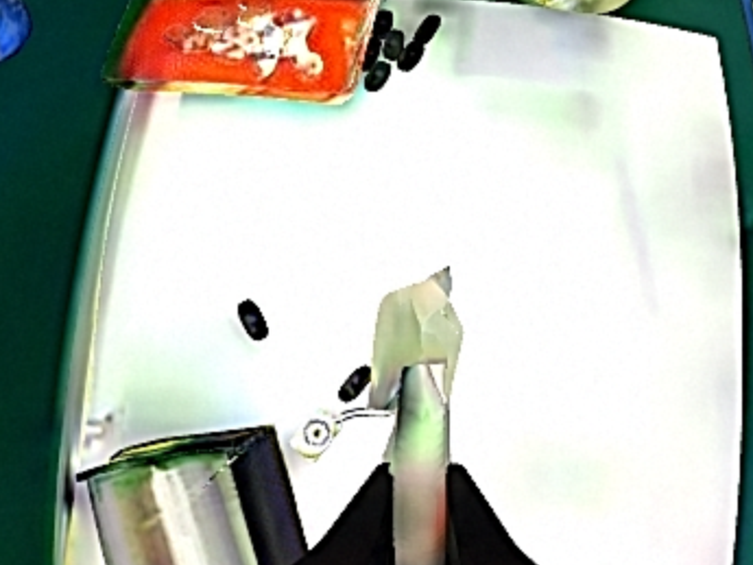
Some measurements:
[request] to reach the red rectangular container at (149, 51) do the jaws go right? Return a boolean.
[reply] false
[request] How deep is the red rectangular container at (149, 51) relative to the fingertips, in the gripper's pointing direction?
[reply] Around 11.4 in to go.
